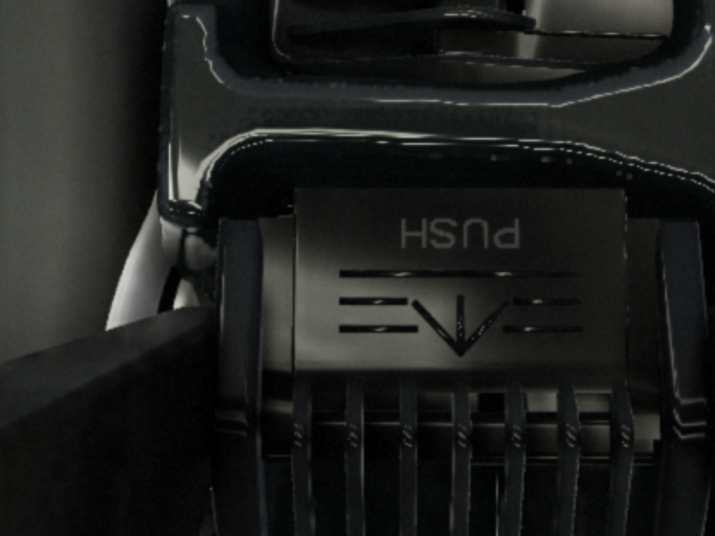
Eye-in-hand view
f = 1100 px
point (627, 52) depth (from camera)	5 in.
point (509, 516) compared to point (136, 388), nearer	Point (136, 388).
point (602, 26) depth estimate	5 in.
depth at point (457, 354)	4 in.
